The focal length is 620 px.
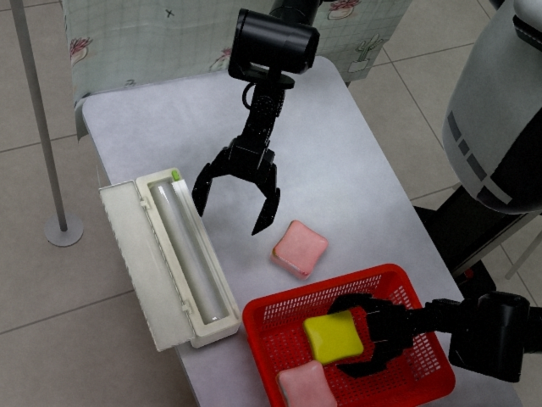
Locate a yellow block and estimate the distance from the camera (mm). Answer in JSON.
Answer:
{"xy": [325, 342], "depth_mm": 1173}

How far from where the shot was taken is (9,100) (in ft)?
7.08

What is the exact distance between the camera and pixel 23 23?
3.817 ft

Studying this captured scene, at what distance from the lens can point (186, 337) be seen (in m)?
1.08

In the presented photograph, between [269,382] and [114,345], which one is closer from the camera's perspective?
[269,382]

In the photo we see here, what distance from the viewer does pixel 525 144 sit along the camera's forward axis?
3.012ft

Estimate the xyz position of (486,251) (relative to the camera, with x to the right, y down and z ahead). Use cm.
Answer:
(52.9, 11.7, 153.4)

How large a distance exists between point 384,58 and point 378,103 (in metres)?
0.24

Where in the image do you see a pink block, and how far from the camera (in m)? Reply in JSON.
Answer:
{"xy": [299, 240], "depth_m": 1.255}

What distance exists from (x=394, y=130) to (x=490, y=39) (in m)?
1.51

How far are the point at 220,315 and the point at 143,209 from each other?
0.25 m

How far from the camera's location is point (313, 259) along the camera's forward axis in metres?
1.24

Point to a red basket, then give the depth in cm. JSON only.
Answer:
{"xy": [268, 373], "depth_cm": 104.9}

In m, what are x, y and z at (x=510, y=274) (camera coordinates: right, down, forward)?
(0.843, 0.249, 2.203)

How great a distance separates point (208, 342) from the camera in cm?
115.1

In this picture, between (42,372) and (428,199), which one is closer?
(42,372)

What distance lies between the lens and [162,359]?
6.103 ft

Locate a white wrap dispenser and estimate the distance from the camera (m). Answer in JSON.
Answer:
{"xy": [174, 296], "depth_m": 1.115}

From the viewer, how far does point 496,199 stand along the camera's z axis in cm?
104.3

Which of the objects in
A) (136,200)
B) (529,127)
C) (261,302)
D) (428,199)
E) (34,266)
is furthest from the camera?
(428,199)

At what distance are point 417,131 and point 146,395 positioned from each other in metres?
1.42
